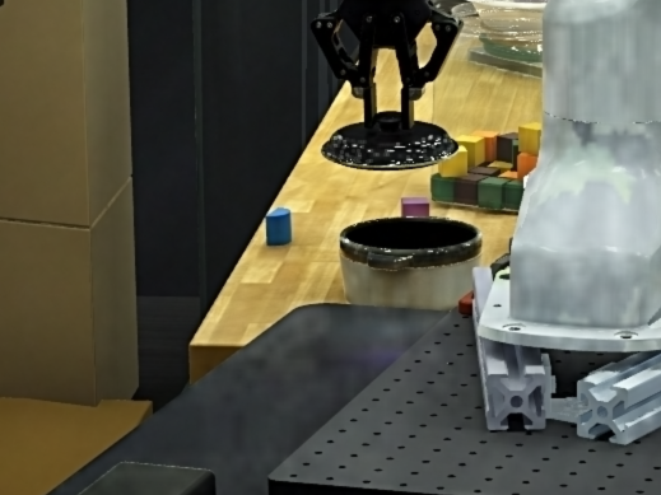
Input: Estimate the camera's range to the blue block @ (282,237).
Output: 289 cm
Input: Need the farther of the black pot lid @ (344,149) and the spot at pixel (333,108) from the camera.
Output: The spot at pixel (333,108)
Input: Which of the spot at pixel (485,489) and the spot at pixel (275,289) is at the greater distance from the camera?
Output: The spot at pixel (275,289)
